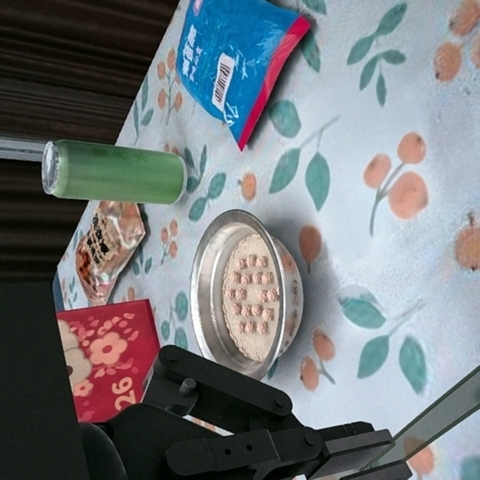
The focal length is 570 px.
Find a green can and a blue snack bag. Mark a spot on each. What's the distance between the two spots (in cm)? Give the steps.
Green can: pixel (73, 172), depth ~ 52.2 cm
Blue snack bag: pixel (226, 47), depth ~ 48.0 cm
Gap in the image plane ~ 17.2 cm
Depth gap = 52.2 - 48.0 = 4.2 cm
Distance = sqrt(gap in the image plane**2 + depth gap**2) = sqrt(17.2**2 + 4.2**2) = 17.7 cm
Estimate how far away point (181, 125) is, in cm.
60.4
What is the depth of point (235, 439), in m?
0.21
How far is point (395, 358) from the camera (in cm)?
35.3
